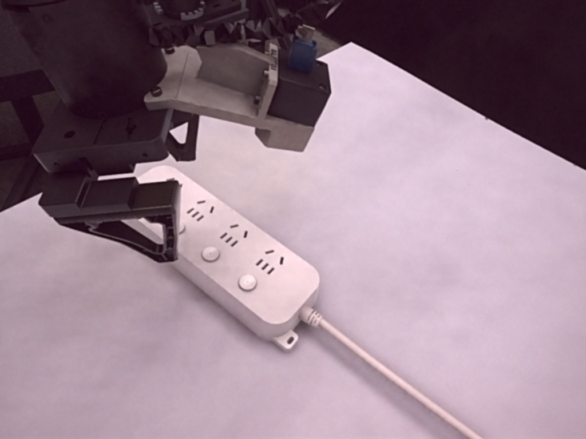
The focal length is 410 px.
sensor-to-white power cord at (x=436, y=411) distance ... 30 cm
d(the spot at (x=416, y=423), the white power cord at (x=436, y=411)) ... 2 cm
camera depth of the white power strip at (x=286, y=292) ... 34 cm
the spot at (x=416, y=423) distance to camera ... 31 cm
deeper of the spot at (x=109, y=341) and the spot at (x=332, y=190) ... The spot at (x=332, y=190)
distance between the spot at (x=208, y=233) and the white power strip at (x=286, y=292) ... 9 cm
